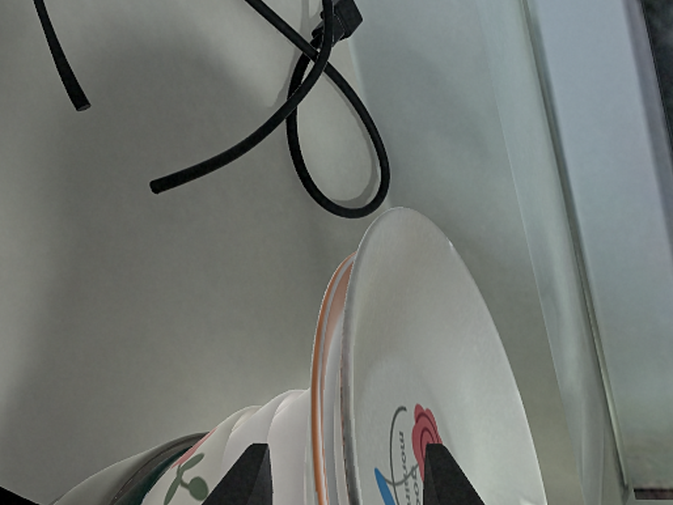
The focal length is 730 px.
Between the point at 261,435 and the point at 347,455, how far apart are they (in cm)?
6.2

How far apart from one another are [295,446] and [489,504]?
133 millimetres

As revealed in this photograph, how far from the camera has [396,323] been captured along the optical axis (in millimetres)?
276

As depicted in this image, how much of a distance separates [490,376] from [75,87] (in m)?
0.23

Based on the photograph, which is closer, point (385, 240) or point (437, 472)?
point (437, 472)

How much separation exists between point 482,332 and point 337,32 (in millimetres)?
269

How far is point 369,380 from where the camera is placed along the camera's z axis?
9.66 inches

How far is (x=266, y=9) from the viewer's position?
0.45 meters

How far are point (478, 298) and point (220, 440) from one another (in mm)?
142

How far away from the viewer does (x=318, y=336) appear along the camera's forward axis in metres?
0.19

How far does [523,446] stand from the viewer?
1.089ft

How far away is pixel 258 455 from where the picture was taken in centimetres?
11.7

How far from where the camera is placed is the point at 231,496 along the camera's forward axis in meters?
0.10

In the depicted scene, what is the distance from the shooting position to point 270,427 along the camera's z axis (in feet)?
0.78

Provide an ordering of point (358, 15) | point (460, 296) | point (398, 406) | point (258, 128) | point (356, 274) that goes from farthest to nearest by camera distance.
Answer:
point (358, 15) → point (258, 128) → point (460, 296) → point (398, 406) → point (356, 274)

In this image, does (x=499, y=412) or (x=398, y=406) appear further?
(x=499, y=412)

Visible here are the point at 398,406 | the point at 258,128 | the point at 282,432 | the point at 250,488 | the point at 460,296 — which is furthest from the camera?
the point at 258,128

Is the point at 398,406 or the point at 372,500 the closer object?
the point at 372,500

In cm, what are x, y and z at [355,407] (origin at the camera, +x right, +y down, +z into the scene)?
(0.6, 4.8, 22.7)

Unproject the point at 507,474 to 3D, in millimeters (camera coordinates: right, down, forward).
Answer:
(76, 99, 322)

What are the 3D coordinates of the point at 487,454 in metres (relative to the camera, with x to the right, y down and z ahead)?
(0.067, 0.089, 0.319)

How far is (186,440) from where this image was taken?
271 millimetres

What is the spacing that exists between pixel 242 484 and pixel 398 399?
16.1 cm
